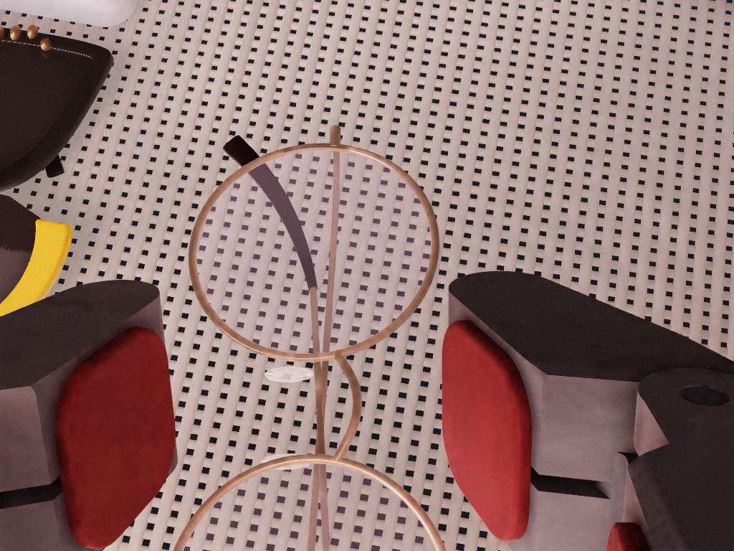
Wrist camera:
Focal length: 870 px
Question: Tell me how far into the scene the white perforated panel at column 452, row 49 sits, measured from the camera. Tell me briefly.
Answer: 0.264 meters, roughly.

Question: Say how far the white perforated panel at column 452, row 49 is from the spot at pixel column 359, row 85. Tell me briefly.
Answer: Straight line: 0.031 meters.

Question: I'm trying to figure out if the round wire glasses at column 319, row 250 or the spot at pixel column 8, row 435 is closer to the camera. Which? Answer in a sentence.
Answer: The nearer one is the spot at pixel column 8, row 435.

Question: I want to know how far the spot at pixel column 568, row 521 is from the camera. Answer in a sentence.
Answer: It's about 0.125 meters away.

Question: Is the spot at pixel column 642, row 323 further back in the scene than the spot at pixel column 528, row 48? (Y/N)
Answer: N

